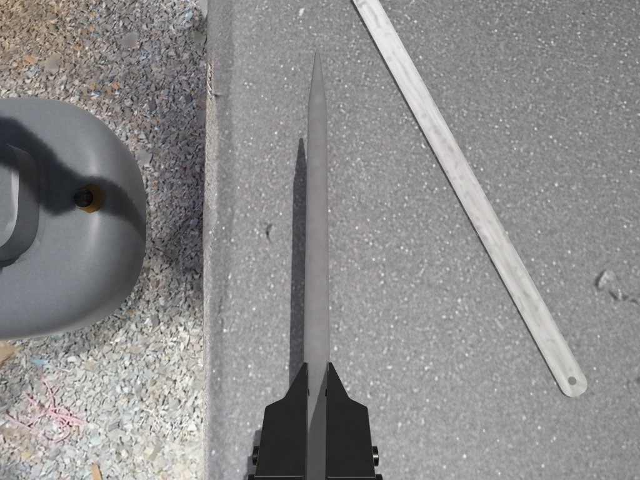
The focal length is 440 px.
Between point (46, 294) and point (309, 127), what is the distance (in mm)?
936

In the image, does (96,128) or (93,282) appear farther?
(96,128)

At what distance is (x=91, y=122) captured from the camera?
100.6cm

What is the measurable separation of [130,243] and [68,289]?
0.549ft

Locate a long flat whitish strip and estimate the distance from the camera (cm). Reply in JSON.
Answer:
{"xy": [456, 172], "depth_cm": 23.1}

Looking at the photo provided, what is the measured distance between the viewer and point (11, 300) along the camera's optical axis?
905mm

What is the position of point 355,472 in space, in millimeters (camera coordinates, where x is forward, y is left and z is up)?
(110, -9, -59)

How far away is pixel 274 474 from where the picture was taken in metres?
0.109

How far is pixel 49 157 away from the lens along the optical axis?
959mm

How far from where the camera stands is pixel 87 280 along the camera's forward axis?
3.048 ft

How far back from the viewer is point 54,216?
0.934 m

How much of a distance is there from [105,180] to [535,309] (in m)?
0.965

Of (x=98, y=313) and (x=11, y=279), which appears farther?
(x=98, y=313)

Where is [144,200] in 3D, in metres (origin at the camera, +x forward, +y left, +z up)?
(1.133, 0.457, 0.102)

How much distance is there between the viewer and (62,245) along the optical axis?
925 millimetres

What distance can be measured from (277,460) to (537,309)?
16.1 centimetres

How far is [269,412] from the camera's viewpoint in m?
0.130

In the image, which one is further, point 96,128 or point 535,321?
point 96,128
